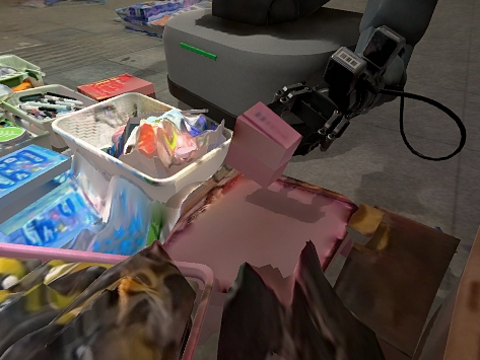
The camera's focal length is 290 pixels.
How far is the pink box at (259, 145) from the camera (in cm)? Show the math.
True span ≈ 8.5 cm
Opposite edges: (241, 173), (279, 116)
Span in pixels = √((279 - 241)² + (173 - 116)²) = 69 px
Depth = focal length · true span / span in pixels = 290 · 8.5 / 69 = 35.7 cm
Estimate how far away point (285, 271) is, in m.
0.312
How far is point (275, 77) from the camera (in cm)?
60.2
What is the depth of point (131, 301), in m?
0.233
